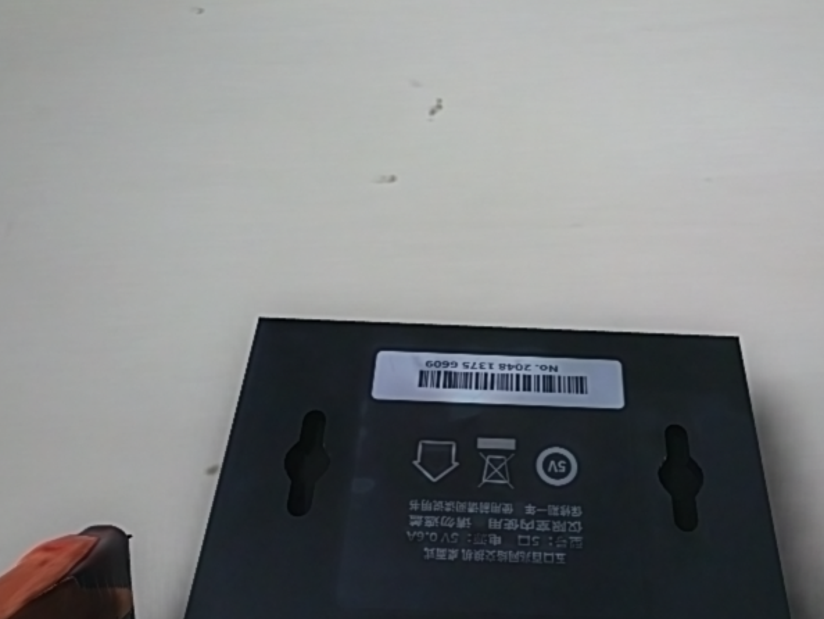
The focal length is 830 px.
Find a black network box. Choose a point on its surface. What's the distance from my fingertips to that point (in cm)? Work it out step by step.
Where the fingertips would meet: at (489, 595), depth: about 11.9 cm
Black network box: at (548, 473), depth: about 12.5 cm
Forward = object depth - fingertip depth = 12.5 - 11.9 = 0.6 cm
Right of the fingertips: about 0.9 cm
Down from the fingertips: about -1.6 cm
Distance = sqrt(forward^2 + right^2 + down^2) = sqrt(0.6^2 + 0.9^2 + (-1.6)^2) = 1.9 cm
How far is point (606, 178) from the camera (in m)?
0.197
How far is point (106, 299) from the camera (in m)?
0.171
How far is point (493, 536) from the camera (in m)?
0.119
